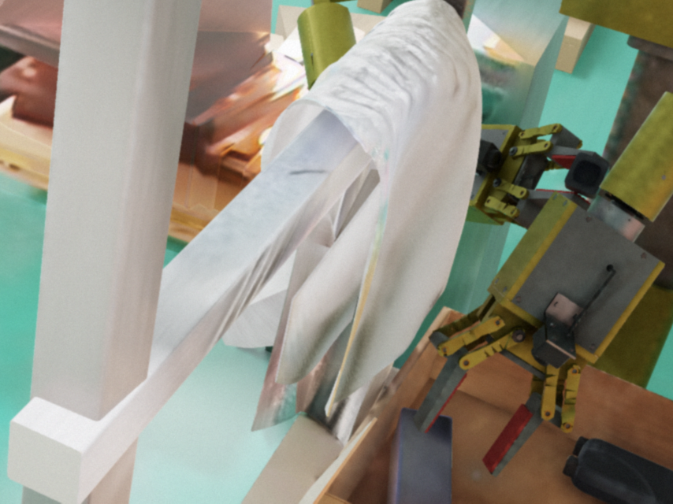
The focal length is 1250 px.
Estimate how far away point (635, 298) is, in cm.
94.2
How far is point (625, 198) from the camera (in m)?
0.924
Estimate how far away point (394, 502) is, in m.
0.956
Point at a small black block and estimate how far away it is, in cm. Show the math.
Position in the image: (594, 169)
Edge pixels: (578, 193), (594, 157)
Span in pixels = √((594 − 578)² + (193 − 157)²) = 39 px
True span ≈ 3.5 cm
Depth = focal length × true span ÷ span in pixels = 1250 × 3.5 ÷ 39 = 112.2 cm
